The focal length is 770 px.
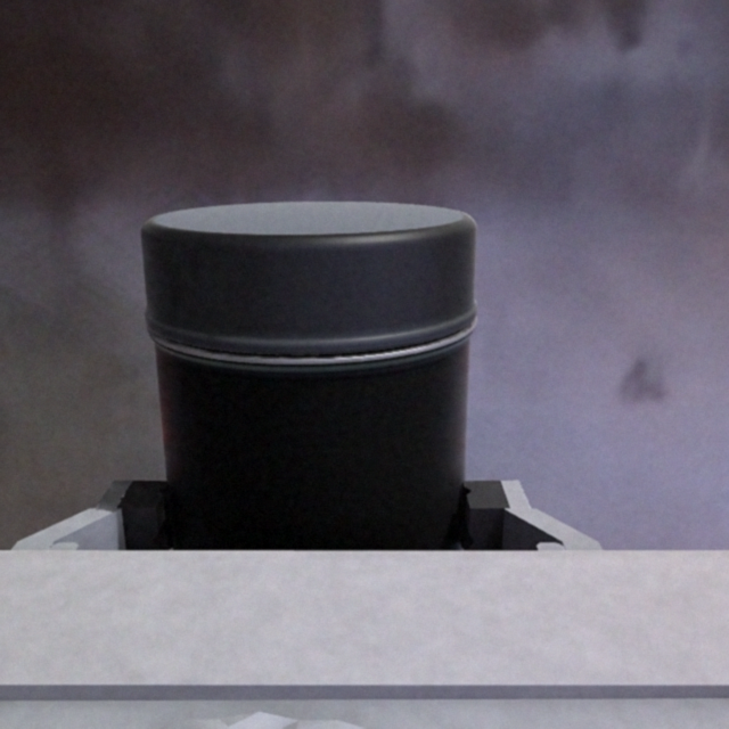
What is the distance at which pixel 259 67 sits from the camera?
353 mm

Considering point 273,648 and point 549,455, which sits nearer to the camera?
point 273,648

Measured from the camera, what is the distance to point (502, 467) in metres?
0.425

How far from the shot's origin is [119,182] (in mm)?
367

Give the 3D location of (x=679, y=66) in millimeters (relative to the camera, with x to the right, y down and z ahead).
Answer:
(149, -140, 363)

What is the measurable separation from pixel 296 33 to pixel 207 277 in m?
0.234

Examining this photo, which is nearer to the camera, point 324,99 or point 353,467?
point 353,467

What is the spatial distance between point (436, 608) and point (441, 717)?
22 millimetres

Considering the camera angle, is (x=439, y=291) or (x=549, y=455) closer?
(x=439, y=291)

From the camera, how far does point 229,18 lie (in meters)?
0.347

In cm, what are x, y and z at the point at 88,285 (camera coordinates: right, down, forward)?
(-13.7, -3.9, 38.3)

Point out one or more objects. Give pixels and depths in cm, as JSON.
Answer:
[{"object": "black cylindrical canister", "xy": [384, 276], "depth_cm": 15.7}]

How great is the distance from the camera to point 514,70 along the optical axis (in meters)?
0.360

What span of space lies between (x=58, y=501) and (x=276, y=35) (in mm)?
269

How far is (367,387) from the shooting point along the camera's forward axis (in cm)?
16.3

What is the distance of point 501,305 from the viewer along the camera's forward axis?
15.48 inches

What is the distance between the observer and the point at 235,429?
16.6 centimetres

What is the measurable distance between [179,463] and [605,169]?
0.278 m
